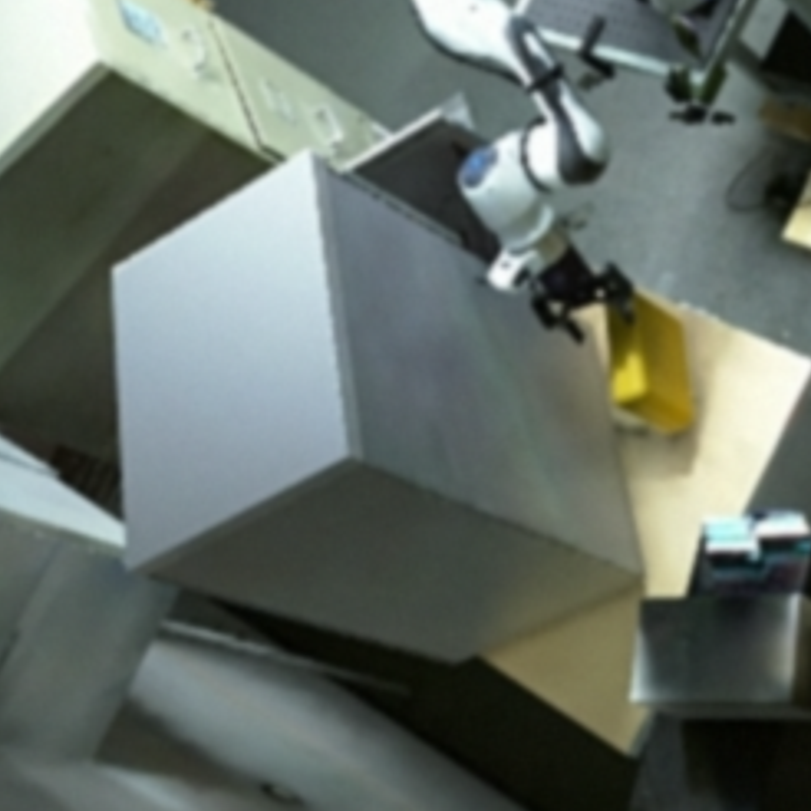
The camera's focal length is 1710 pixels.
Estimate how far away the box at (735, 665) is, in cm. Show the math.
Real size ≈ 14.8 cm
Opposite edges: (734, 718), (737, 597)
Size in the image = √((737 - 734)² + (718 - 597)²) = 121 px
Depth = focal length · real size / size in the image = 1710 · 14.8 / 121 = 209.2 cm
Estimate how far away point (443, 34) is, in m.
2.384
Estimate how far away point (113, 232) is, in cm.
275.2
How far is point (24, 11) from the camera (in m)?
2.658
